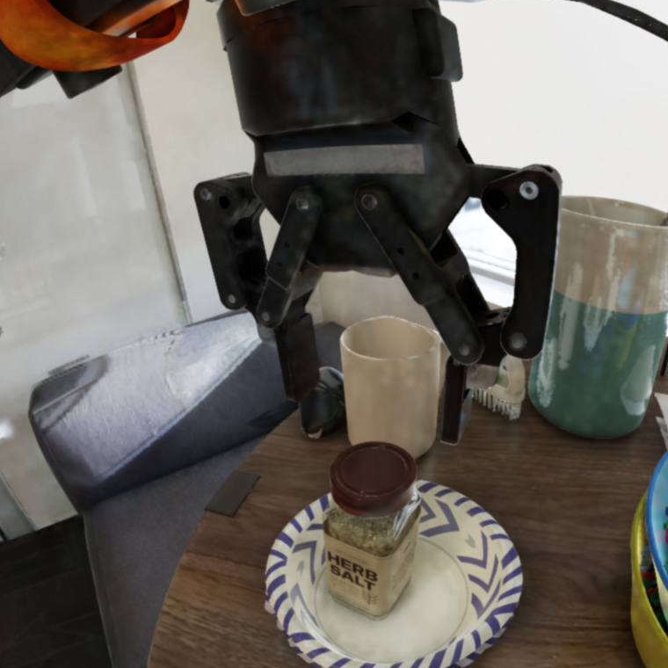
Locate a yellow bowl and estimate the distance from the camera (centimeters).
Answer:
(649, 638), 15.5 centimeters

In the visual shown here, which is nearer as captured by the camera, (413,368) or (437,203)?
(437,203)

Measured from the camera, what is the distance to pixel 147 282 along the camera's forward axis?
1.51 metres

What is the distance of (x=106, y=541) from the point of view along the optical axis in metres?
1.06

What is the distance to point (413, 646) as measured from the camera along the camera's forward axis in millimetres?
215

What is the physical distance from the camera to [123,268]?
1.44 metres

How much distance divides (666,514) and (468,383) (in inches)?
7.40

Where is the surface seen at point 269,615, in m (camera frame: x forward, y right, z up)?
(0.243, -0.035, -0.177)

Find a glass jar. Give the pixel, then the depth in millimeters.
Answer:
(367, 559), 207 millimeters

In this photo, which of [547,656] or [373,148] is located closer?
[373,148]

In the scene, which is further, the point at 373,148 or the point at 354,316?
the point at 354,316

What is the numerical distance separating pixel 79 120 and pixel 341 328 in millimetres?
1216

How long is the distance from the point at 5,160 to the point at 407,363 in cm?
145.5

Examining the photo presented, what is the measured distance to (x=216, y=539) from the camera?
30.3 centimetres

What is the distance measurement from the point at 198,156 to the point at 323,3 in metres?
1.55

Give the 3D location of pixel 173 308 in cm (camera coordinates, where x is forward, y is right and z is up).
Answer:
(159.5, -59.2, 9.9)

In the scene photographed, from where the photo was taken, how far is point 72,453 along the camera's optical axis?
1136 mm

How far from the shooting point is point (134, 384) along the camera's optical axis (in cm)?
124.0

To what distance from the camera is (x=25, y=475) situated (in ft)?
4.64
